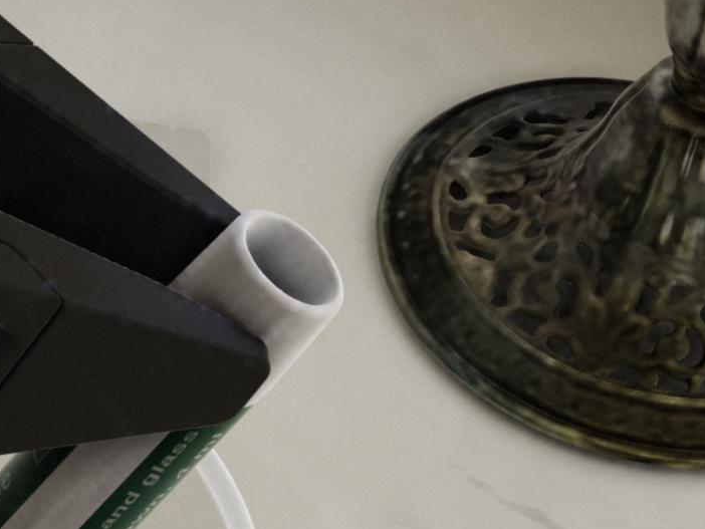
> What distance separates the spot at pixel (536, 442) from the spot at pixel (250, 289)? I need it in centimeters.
23.8 centimeters
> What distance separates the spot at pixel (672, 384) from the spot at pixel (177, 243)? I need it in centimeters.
24.9 centimeters
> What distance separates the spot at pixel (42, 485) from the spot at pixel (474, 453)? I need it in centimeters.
21.5 centimeters
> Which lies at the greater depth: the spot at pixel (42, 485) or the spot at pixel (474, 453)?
The spot at pixel (474, 453)
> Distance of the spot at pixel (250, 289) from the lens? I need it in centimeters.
51.8 centimeters
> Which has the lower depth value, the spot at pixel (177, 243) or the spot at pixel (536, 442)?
The spot at pixel (177, 243)
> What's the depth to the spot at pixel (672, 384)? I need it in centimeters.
76.8 centimeters
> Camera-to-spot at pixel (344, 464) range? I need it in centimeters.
73.7 centimeters
